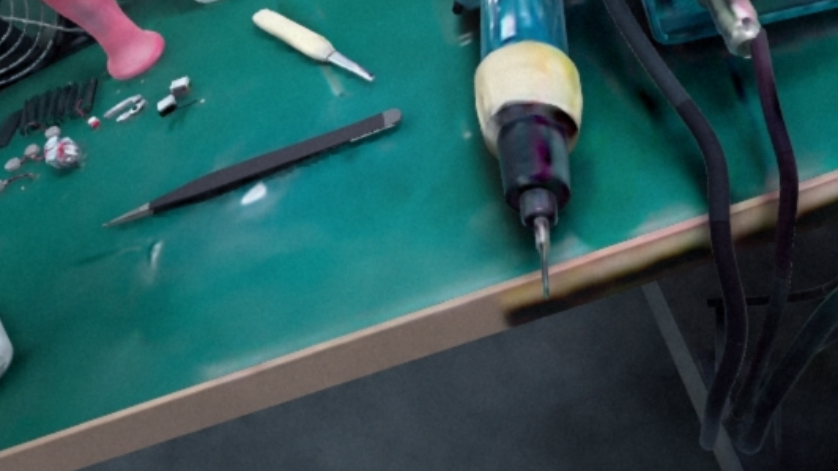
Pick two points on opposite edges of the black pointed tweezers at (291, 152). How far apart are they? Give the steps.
Real span ~ 13.1 cm
Opposite edges: (109, 226), (399, 110)
Apparent span = sqrt((399 - 109)**2 + (226 - 110)**2) = 312 px
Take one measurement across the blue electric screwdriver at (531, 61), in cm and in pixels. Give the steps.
Real span ~ 3.0 cm
Opposite edges: (475, 70), (568, 56)
Apparent span = sqrt((568 - 475)**2 + (70 - 56)**2) = 94 px
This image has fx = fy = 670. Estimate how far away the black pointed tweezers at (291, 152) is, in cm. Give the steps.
Depth = focal length * real span / apparent span = 670 * 13.1 / 312 = 28.1 cm
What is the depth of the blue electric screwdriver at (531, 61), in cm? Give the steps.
Depth = focal length * real span / apparent span = 670 * 3.0 / 94 = 21.4 cm
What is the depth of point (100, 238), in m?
0.28
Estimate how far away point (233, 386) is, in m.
0.22
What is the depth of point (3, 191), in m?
0.33
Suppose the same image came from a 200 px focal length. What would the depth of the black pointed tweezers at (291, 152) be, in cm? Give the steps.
Depth = focal length * real span / apparent span = 200 * 13.1 / 312 = 8.4 cm
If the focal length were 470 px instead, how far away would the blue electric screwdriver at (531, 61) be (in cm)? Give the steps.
Depth = focal length * real span / apparent span = 470 * 3.0 / 94 = 15.0 cm
